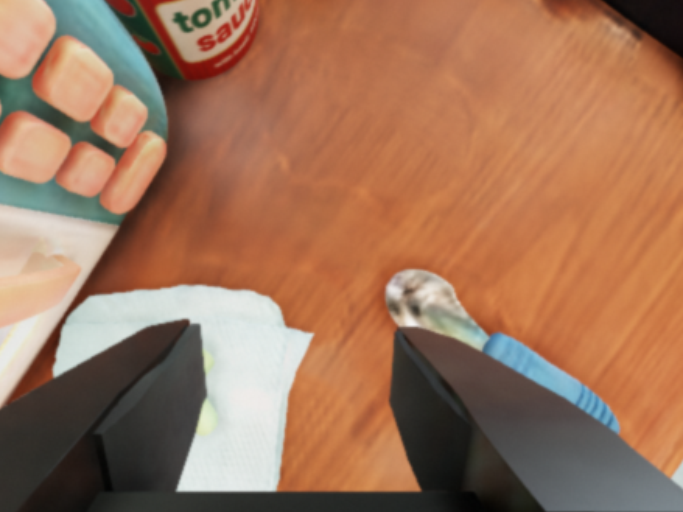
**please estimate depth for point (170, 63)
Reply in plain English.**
Along the camera's viewing axis, point (170, 63) is 12.7cm out.

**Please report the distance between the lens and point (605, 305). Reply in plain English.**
Point (605, 305) sits 17.9cm from the camera.

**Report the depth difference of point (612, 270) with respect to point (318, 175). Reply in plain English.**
The difference in camera distance, point (612, 270) minus point (318, 175), is 2.7cm.

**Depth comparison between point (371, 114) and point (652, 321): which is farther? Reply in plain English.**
Of point (371, 114) and point (652, 321), the one with the larger depth is point (652, 321).

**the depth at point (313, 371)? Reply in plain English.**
Point (313, 371) is at a depth of 15.2cm.

